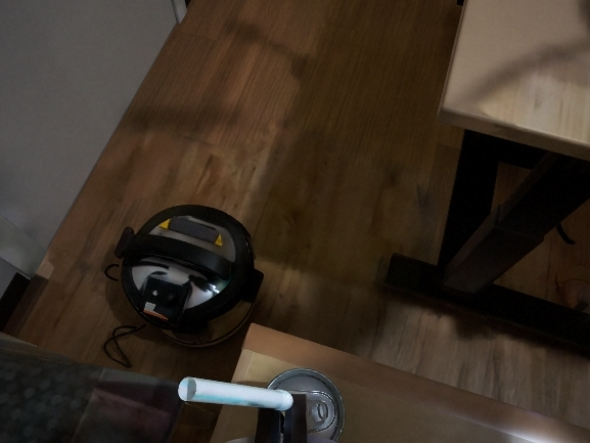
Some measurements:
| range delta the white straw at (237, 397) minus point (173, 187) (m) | -1.21 |
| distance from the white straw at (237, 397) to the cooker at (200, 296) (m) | 0.86 |
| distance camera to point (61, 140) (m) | 1.19 |
